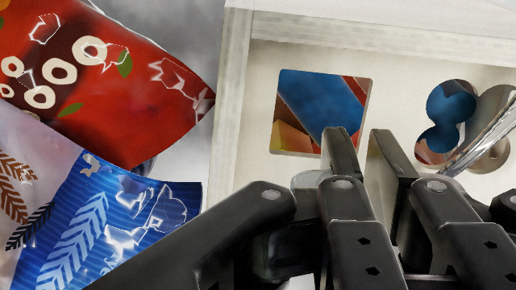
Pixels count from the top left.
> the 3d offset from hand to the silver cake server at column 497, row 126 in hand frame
right 51 millimeters, then up 6 millimeters, then forward 10 millimeters
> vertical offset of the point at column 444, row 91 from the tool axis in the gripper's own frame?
down 12 millimeters
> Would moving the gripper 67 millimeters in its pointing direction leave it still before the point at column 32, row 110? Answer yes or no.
yes
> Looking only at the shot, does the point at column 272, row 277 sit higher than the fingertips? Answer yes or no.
no
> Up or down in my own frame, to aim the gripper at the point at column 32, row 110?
down
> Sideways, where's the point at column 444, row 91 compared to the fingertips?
right 64 millimeters
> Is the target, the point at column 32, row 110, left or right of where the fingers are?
left
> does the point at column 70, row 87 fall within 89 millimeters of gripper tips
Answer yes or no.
no
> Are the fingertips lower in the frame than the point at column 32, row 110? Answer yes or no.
yes
